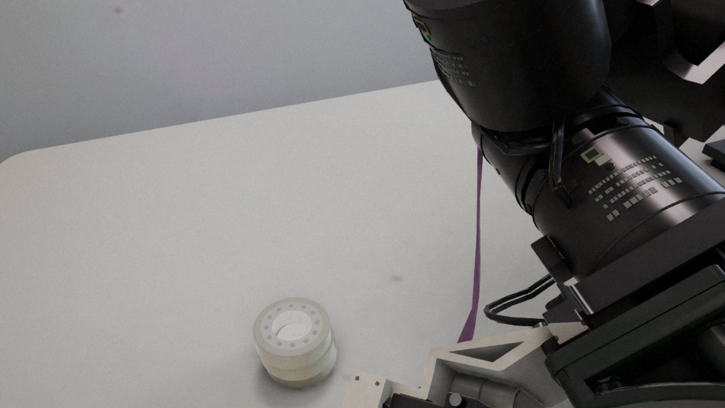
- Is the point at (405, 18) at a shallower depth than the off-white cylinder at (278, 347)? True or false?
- false
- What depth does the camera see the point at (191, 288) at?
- about 40.4 centimetres
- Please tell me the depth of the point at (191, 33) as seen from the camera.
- about 159.7 centimetres
